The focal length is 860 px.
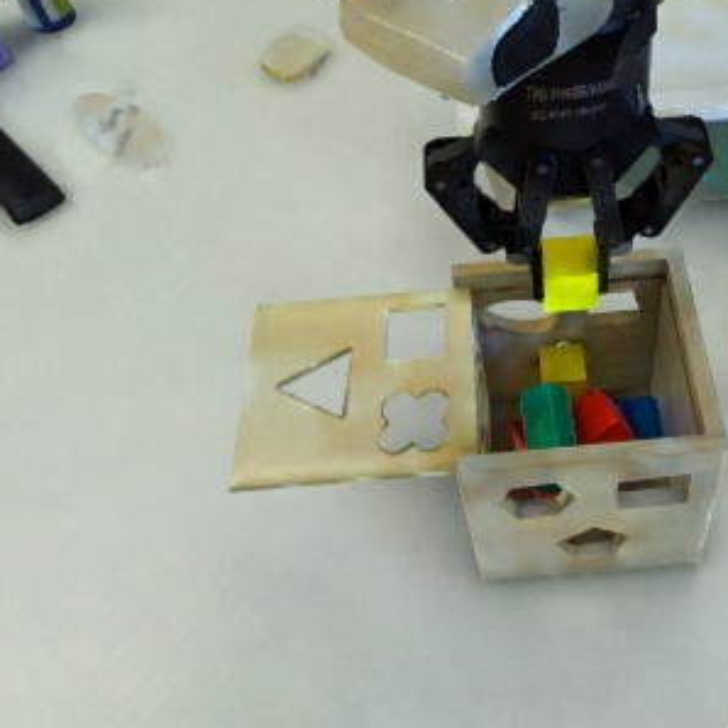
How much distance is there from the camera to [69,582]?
61.2 centimetres

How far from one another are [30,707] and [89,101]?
1.966ft

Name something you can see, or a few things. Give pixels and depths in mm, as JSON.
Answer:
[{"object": "small yellow cube", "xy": [565, 255], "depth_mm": 453}, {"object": "wooden shape sorter cube", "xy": [670, 506], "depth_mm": 456}]

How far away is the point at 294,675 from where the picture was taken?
0.540m

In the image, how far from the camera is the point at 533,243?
0.420 m

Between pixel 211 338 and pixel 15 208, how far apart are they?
0.240 meters

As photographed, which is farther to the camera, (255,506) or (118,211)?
(118,211)

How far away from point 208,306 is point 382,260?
0.144 m

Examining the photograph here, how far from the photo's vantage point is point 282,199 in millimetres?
791

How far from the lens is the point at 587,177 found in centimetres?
37.8

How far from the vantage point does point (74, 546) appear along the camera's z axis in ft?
2.058

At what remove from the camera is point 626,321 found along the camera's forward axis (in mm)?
532

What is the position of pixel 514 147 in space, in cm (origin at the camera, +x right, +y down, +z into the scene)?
(6.8, -9.7, 37.6)

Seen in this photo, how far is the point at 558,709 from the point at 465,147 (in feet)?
1.060

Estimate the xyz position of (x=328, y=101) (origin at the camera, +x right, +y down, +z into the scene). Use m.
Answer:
(-0.030, -0.261, 0.862)

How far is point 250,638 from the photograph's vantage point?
1.837 ft
